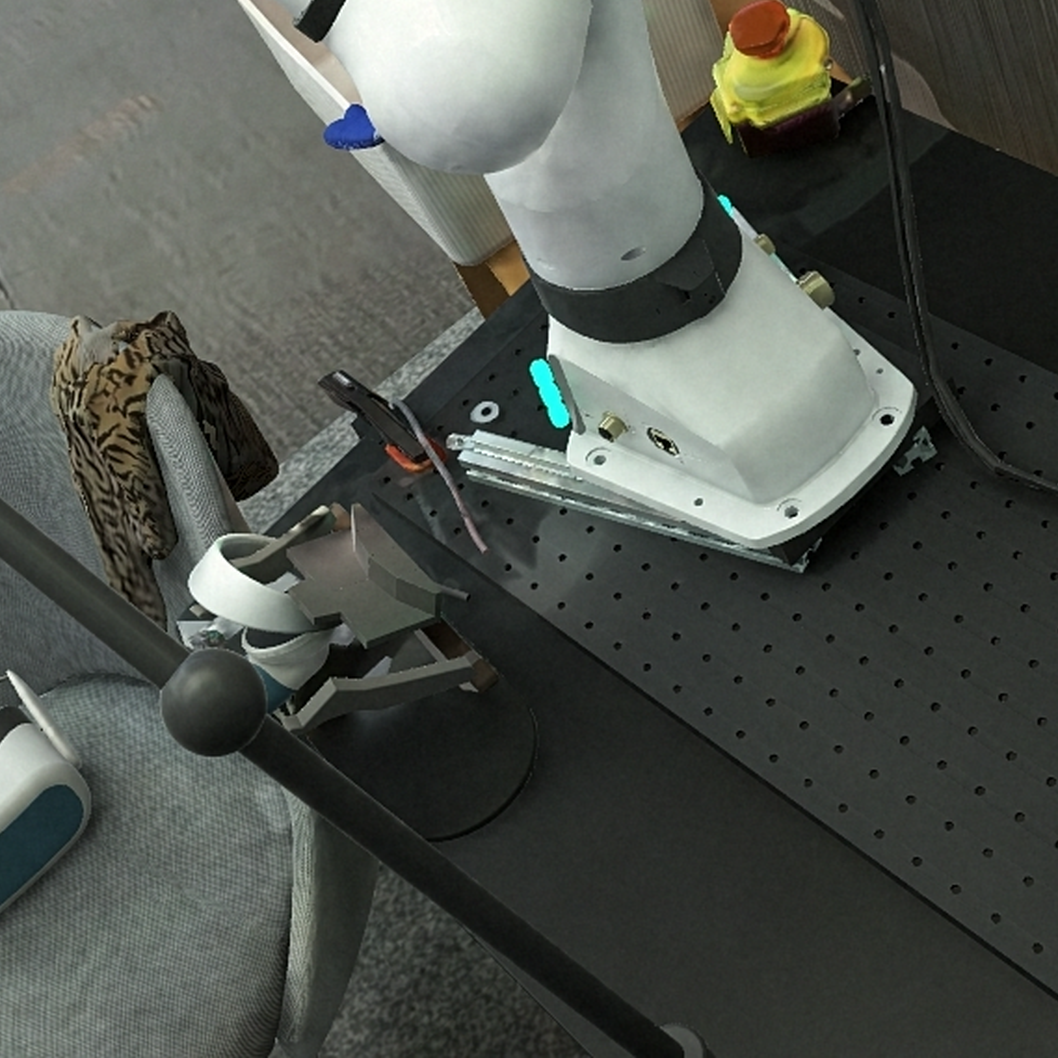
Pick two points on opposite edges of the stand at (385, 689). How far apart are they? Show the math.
Real size: about 20.4 cm
Edge pixels: (273, 543), (488, 822)
Size in the image = sqrt((488 - 273)^2 + (822 - 543)^2) = 352 px
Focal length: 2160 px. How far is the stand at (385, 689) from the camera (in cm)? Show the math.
Distance = focal length * real size / size in the image = 2160 * 20.4 / 352 = 125.2 cm
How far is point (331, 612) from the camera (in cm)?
120.2
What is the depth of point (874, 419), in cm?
124.0
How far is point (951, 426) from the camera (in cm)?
123.0
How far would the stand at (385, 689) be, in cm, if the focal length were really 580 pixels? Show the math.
Distance = focal length * real size / size in the image = 580 * 20.4 / 352 = 33.6 cm
